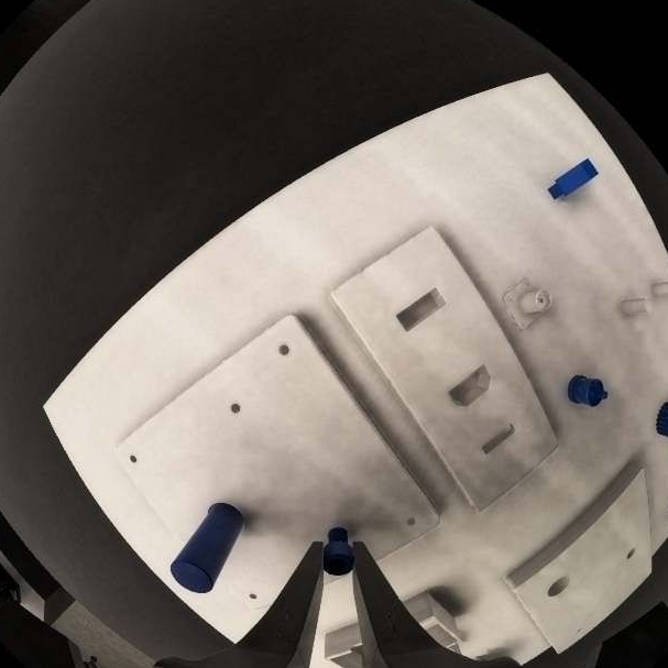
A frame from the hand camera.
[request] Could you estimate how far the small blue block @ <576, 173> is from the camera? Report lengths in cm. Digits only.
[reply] 10.0
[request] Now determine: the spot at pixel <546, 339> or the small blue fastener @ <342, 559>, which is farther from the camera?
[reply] spot at pixel <546, 339>
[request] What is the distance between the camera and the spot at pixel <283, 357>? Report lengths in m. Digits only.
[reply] 0.115
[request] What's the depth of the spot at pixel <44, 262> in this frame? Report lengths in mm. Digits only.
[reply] 133
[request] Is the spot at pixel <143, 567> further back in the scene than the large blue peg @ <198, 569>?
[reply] yes
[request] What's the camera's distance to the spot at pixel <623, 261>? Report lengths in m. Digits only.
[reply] 0.121
